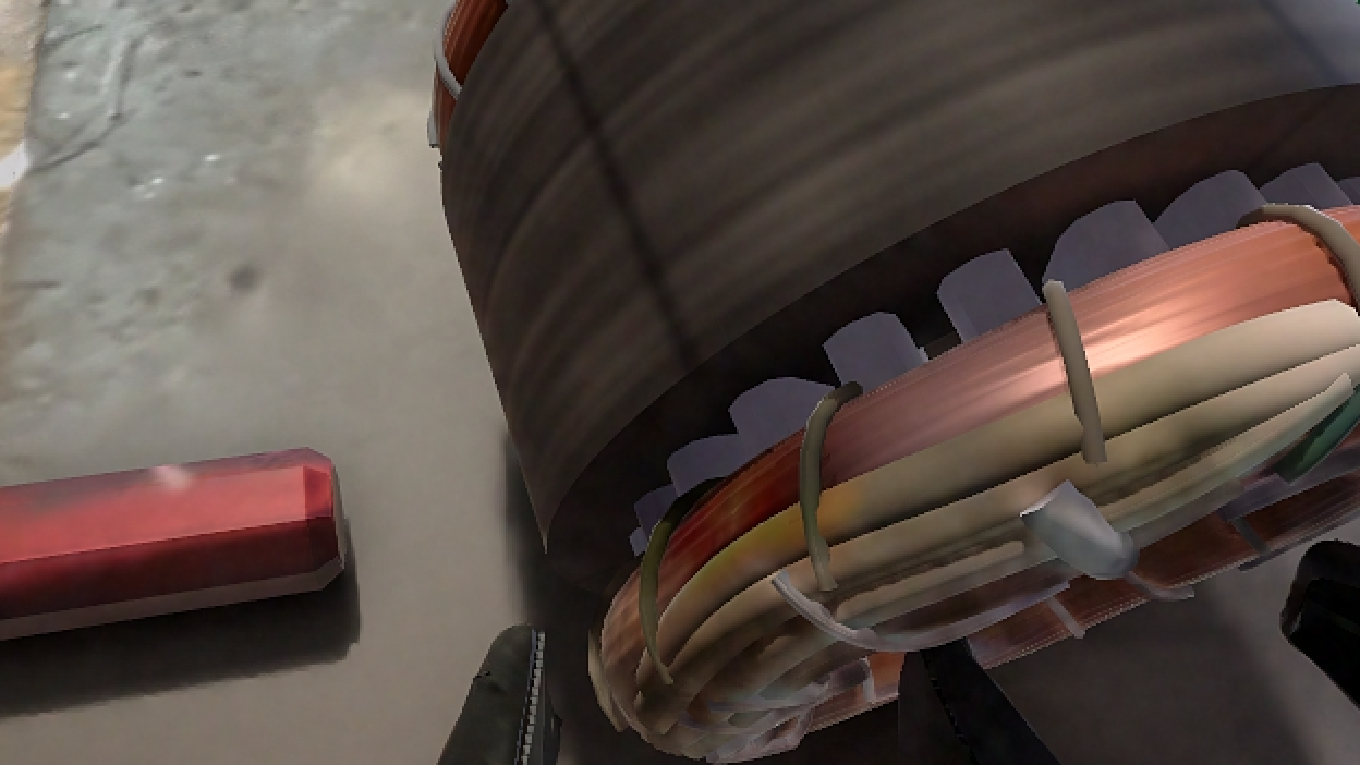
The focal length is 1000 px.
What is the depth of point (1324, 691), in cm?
16.3
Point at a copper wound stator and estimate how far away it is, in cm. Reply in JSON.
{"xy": [816, 171], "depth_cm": 7.9}
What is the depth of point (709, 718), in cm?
8.7
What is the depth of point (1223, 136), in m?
0.08
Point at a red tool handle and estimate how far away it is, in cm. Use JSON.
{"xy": [77, 545], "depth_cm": 13.4}
